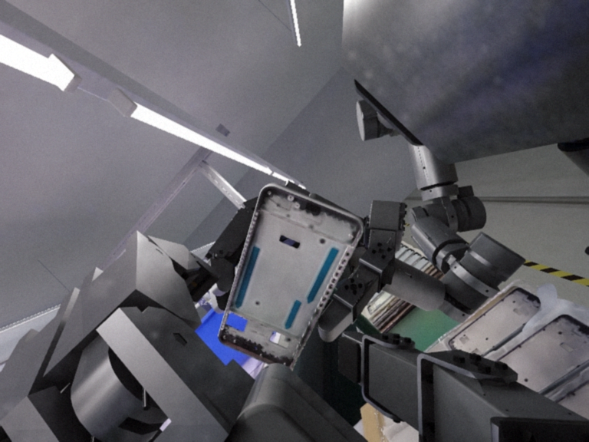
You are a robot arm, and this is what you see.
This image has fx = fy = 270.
The white plastic frame tray at pixel x=557, y=305 lies at a distance from the spot at pixel x=153, y=102 of about 80 centimeters.
The picture puts the white plastic frame tray at pixel x=557, y=305 at a depth of 41 centimeters.
The nearer to the camera, of the spot at pixel x=155, y=297 and the spot at pixel x=196, y=162, is the spot at pixel x=155, y=297.
The distance from the camera to the spot at pixel x=153, y=102 comes out to 55 centimeters.
In terms of distance to the camera, between the spot at pixel x=561, y=384 and the spot at pixel x=176, y=117 the larger belongs to the spot at pixel x=176, y=117.
The estimated depth of the spot at pixel x=477, y=6 from the camera is 16 centimeters.
